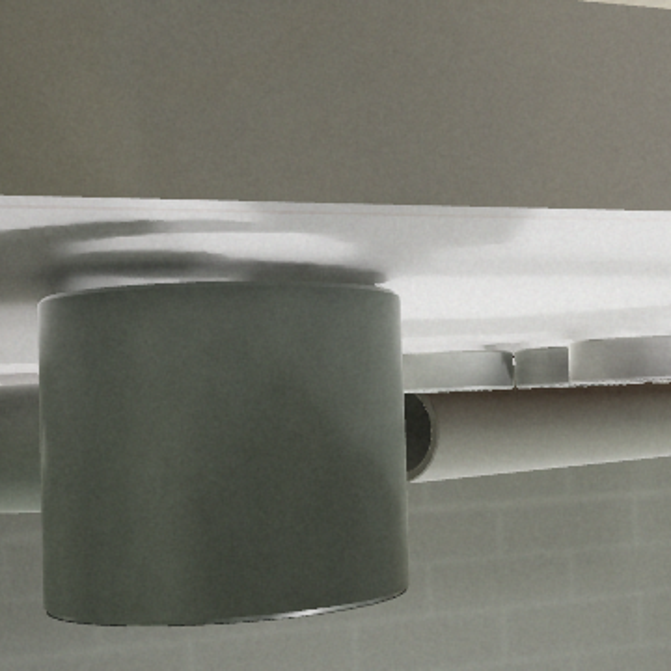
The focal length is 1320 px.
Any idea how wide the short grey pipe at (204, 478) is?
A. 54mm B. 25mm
B
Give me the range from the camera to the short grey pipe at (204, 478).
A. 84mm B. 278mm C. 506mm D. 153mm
A
